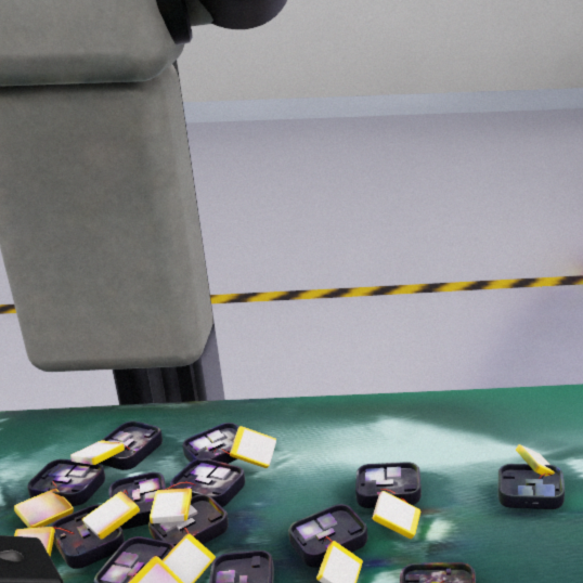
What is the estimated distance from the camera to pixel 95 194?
0.78m

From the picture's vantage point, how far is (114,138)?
2.480 ft

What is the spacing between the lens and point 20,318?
84.4cm

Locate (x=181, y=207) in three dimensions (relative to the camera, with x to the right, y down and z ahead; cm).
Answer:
(-9.6, -7.5, 79.5)

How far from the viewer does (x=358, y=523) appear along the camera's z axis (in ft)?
2.04

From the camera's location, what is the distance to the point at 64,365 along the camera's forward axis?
857mm

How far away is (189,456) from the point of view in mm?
725

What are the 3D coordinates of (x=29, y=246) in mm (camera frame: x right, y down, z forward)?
(-229, -40, 806)

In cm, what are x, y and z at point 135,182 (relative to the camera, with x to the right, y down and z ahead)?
(-13.1, -9.4, 77.1)

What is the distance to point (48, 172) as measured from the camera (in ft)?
2.54

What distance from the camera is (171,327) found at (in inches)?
32.60

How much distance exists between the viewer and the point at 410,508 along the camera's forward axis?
0.63m
